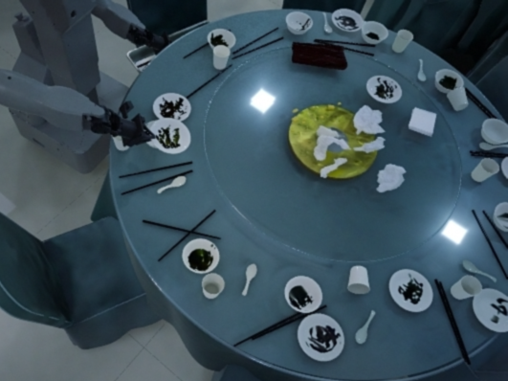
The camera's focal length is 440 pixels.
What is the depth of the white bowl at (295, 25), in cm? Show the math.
True size: about 10.8 cm
Opposite edges: (287, 22), (312, 22)
Size in pixels = 312 - 287 = 25 px
Distance = focal length * true size / size in pixels = 440 * 10.8 / 25 = 190.1 cm
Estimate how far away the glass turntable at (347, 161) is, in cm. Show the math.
True size: about 96.8 cm
Opposite edges: (213, 94), (451, 213)
Size in pixels = sqrt((451 - 213)^2 + (213 - 94)^2) = 266 px
Distance = focal length * true size / size in pixels = 440 * 96.8 / 266 = 160.1 cm
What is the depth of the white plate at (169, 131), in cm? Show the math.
True size: about 12.1 cm
Opposite edges: (155, 135), (190, 135)
Size in pixels = 190 - 155 = 35 px
Distance = focal length * true size / size in pixels = 440 * 12.1 / 35 = 152.1 cm
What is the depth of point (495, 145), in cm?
172.0
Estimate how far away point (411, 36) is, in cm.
187.7
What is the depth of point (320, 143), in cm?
160.7
